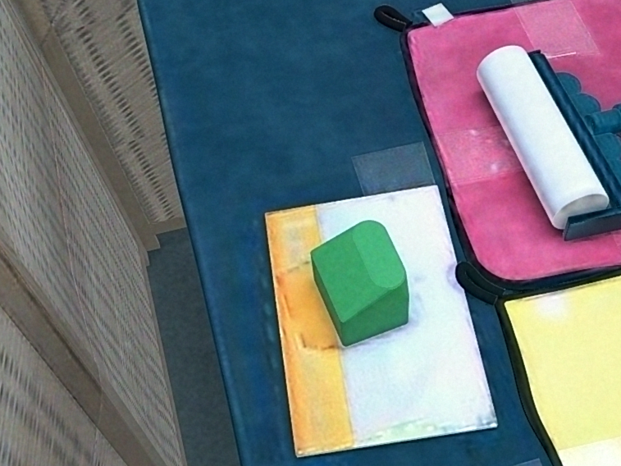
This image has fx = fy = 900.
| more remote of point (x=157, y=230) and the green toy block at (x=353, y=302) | point (x=157, y=230) |
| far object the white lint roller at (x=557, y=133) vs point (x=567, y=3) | point (x=567, y=3) |
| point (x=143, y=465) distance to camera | 100 cm |
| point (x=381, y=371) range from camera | 65 cm |
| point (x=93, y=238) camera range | 113 cm |
